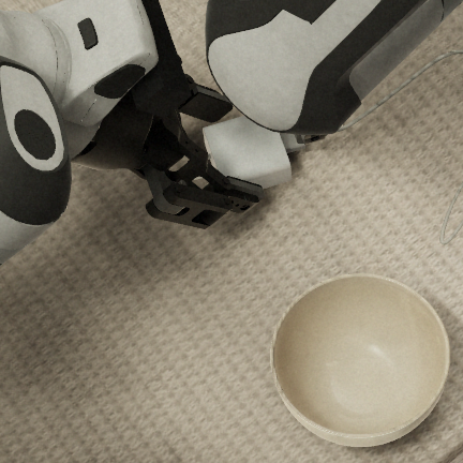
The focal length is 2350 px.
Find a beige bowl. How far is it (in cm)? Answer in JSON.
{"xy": [376, 373], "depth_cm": 153.8}
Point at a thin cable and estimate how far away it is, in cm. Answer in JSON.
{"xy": [412, 78], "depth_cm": 161.6}
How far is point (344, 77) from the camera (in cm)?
124.1
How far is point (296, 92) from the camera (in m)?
1.26
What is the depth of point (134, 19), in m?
1.43
